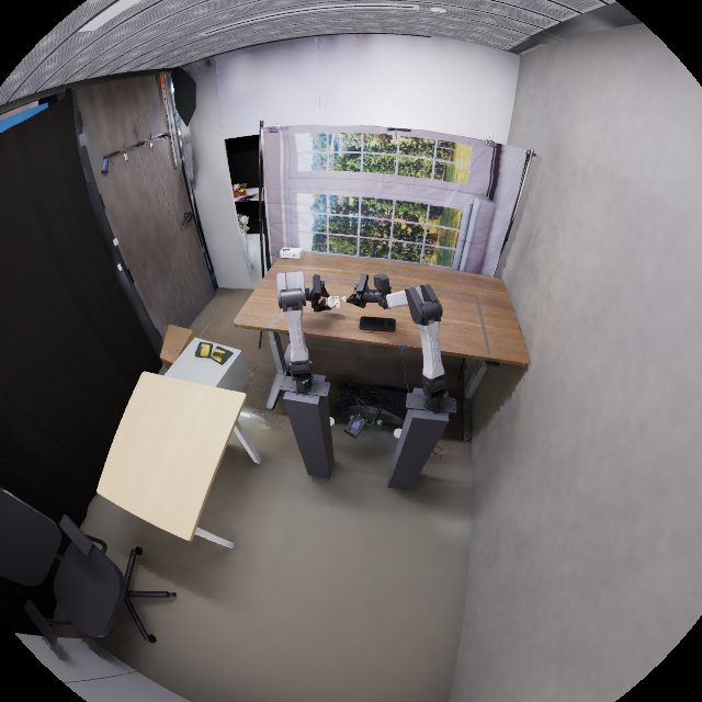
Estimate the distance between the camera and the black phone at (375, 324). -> Around 1.41 m.
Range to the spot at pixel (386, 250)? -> Around 1.82 m.
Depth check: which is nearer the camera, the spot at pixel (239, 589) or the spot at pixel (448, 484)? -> The spot at pixel (239, 589).
